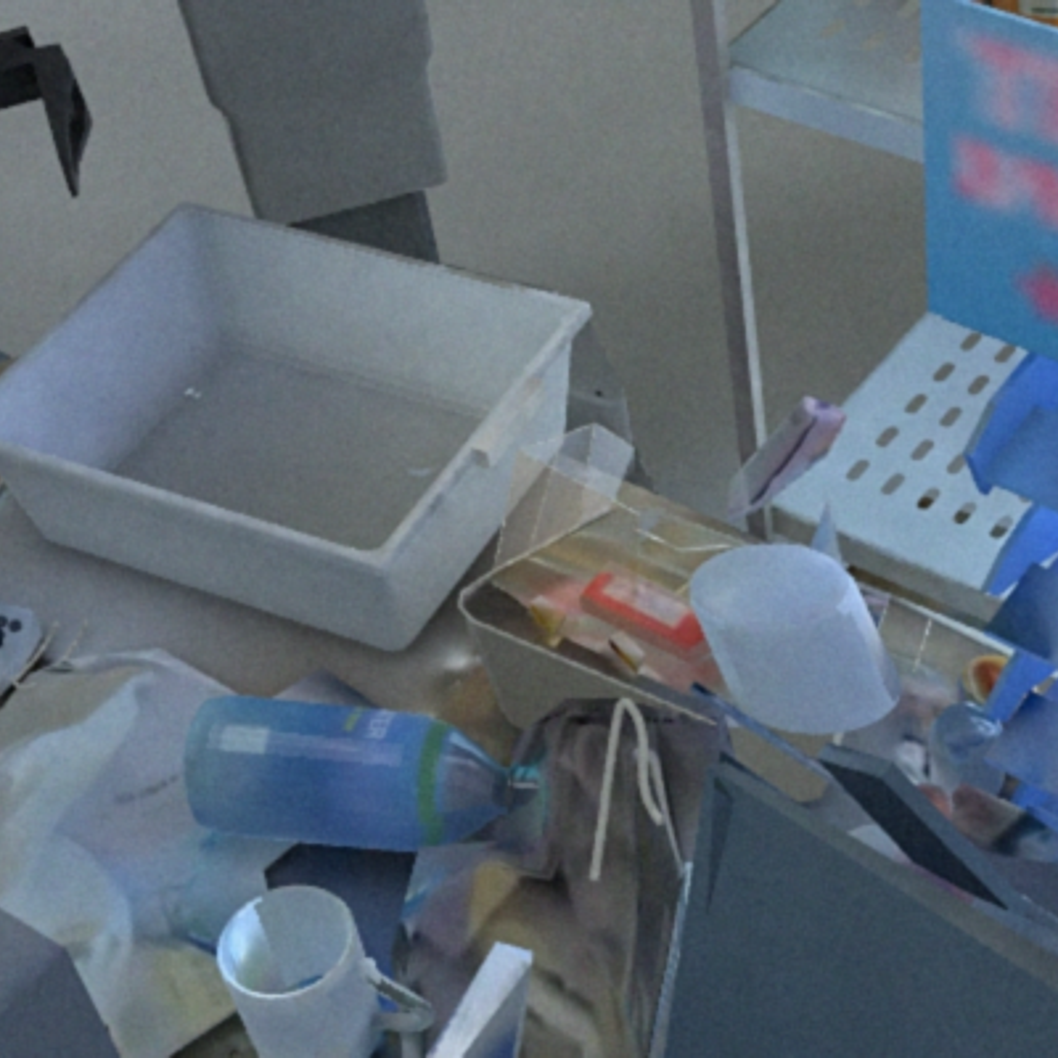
> Does the blue bottle at pixel <300, 773> have a width larger than 0.05m?
Yes
> Report the longest visible dimension of the blue bottle at pixel <300, 773>. In meters, please. Answer in a sentence.
The real-world length of the blue bottle at pixel <300, 773> comes to approximately 0.2m.
> Find the depth of the white mug. In meters, please. Answer in a sentence.
The distance between the lens and the white mug is 1.2m.
> Depth to the clear tray at pixel <577, 488>, please. In meters, please. Answer in a sentence.
The camera sees the clear tray at pixel <577, 488> at a depth of 1.3m.
